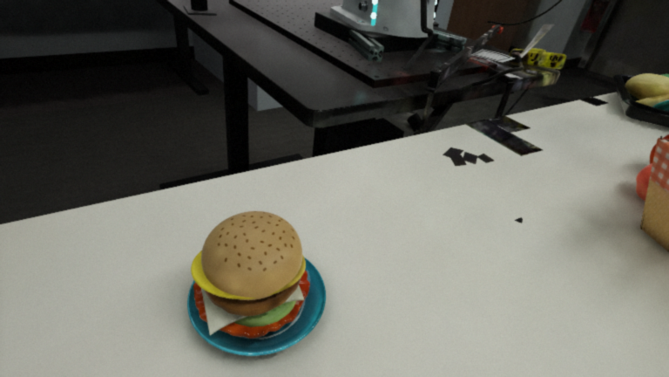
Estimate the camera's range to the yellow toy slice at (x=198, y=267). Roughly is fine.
25 cm

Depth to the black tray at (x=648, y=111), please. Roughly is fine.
68 cm

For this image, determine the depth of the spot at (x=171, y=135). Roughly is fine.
203 cm

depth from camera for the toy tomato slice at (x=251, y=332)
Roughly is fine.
24 cm

